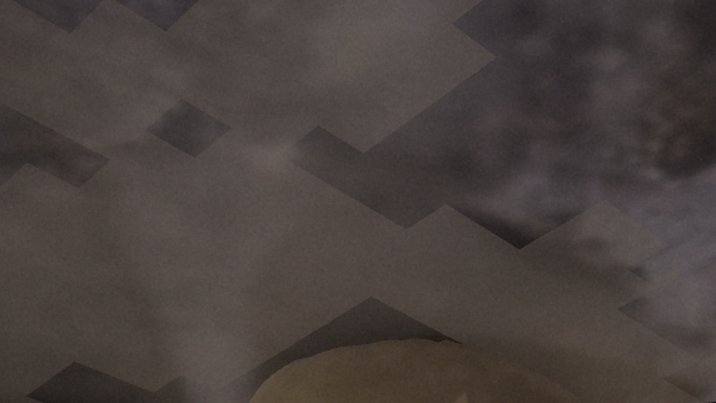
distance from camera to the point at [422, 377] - 9.5 centimetres
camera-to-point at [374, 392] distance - 9.3 centimetres
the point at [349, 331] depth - 11.0 centimetres
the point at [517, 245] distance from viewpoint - 9.9 centimetres
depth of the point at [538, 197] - 9.4 centimetres
